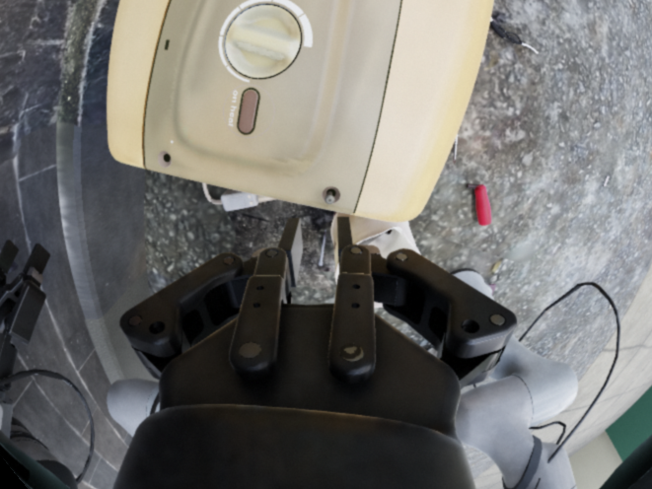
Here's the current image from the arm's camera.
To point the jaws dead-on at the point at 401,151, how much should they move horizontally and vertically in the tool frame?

Right 58mm, up 36mm

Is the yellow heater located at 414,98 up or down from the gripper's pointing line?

Up

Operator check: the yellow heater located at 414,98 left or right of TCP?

Right

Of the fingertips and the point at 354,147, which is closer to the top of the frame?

The point at 354,147

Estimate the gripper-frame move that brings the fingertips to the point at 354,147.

Right 23mm, up 39mm, forward 56mm

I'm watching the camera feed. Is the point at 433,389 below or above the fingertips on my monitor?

Below

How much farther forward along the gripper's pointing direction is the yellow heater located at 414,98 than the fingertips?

59mm

